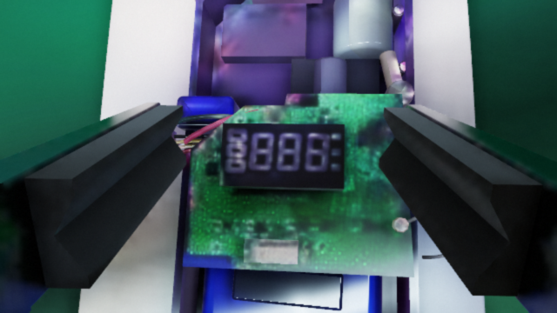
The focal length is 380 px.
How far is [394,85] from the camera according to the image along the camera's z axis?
0.157m

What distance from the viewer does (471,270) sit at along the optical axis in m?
0.065

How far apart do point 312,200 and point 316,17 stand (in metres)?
0.104

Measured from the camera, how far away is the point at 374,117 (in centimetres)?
14.8

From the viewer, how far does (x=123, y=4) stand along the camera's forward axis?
214mm

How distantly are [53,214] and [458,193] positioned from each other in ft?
0.246

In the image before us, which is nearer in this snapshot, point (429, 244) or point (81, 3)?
point (429, 244)

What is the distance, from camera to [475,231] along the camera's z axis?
6.9 centimetres

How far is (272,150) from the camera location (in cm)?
13.9

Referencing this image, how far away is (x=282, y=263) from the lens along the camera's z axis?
139 millimetres

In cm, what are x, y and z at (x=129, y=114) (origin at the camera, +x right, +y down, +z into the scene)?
(-4.1, -1.2, 10.4)

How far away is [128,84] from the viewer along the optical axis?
0.206 meters

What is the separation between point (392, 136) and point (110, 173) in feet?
0.346

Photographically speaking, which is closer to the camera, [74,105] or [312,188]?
[312,188]

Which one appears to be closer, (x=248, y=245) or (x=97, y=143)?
(x=97, y=143)

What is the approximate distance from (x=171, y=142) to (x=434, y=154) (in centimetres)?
8.0

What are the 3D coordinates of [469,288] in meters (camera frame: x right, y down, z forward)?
(0.032, 0.022, 0.065)
